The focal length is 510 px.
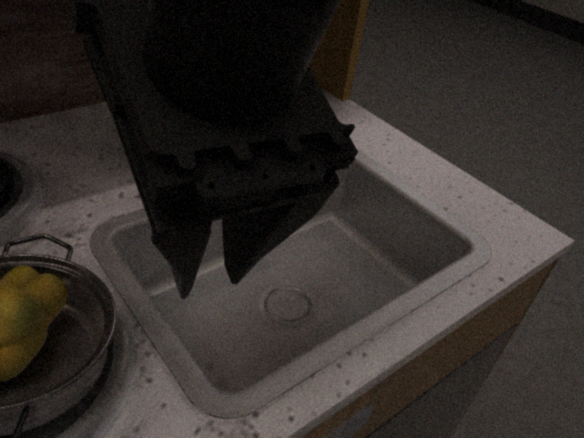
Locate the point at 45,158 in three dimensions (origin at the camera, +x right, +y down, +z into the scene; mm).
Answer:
(-207, -51, 432)

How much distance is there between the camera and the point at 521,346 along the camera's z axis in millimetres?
1135

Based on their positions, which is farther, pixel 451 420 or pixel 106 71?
pixel 451 420

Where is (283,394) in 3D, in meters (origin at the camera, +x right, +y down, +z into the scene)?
(-0.005, 0.098, 0.286)

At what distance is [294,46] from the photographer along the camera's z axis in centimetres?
15.3

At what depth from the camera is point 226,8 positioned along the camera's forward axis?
5.45 inches

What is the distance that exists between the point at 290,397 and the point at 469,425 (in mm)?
816

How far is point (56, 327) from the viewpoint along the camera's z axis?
292 mm

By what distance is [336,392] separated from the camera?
0.29 metres

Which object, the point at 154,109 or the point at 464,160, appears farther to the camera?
the point at 464,160

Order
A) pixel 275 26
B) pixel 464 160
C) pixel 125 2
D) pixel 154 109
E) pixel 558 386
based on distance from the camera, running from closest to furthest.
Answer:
1. pixel 275 26
2. pixel 154 109
3. pixel 125 2
4. pixel 558 386
5. pixel 464 160

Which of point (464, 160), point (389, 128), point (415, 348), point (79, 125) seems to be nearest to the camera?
point (415, 348)

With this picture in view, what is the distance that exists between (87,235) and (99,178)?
7.1cm

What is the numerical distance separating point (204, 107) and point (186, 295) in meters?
0.11

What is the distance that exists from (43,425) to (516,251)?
13.60 inches

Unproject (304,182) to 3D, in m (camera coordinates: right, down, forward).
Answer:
(0.004, -0.013, 0.186)

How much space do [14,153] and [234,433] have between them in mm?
311

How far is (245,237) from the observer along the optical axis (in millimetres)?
238

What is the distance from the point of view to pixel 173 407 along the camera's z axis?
27.3 centimetres

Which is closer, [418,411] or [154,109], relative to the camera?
[154,109]

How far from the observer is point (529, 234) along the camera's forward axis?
0.43 m

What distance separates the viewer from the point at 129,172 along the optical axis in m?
0.43

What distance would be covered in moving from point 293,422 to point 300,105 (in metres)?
0.17
